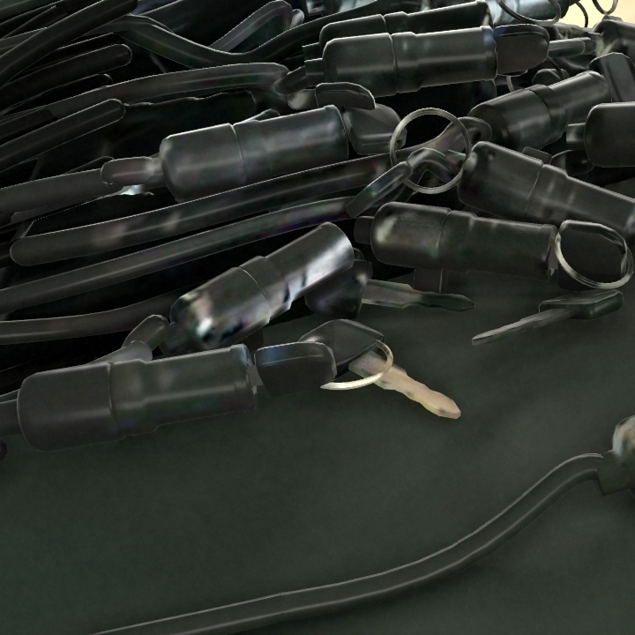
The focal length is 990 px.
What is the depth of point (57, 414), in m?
0.242
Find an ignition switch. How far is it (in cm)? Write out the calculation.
Location: (72, 418)
Edge pixels: (117, 360), (130, 435)
Size in pixels = √((130 − 117)² + (435 − 360)²) = 76 px
Actual size ≈ 1.9 cm
Distance = focal length × actual size / size in pixels = 990 × 1.9 / 76 = 24.8 cm
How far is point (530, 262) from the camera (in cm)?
29.6
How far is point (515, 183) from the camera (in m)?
0.305
